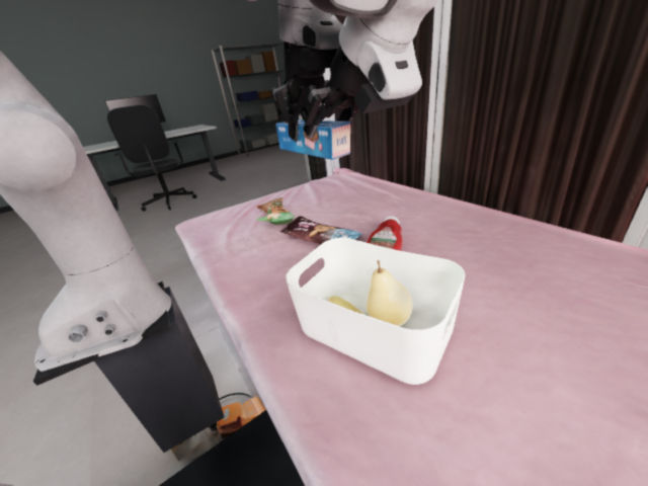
Input: Checking: how far is the yellow pear at pixel x=382, y=301 from my camera right now?
Output: The depth of the yellow pear at pixel x=382, y=301 is 435 millimeters.
Input: how far between the yellow pear at pixel x=382, y=301 and the white bin at pixel x=435, y=310
Output: A straight line from the yellow pear at pixel x=382, y=301 to the white bin at pixel x=435, y=310 would be 107 millimeters long.
Input: The spot at pixel x=576, y=91 from the spot at pixel x=402, y=180, distance?
Output: A straight line from the spot at pixel x=576, y=91 to the spot at pixel x=402, y=180 would be 544 millimeters long.
Input: Which one is closer to the lens, the spot at pixel x=306, y=377 or the spot at pixel x=576, y=91, in this image?
Output: Between the spot at pixel x=576, y=91 and the spot at pixel x=306, y=377, the nearer to the camera turns out to be the spot at pixel x=306, y=377.
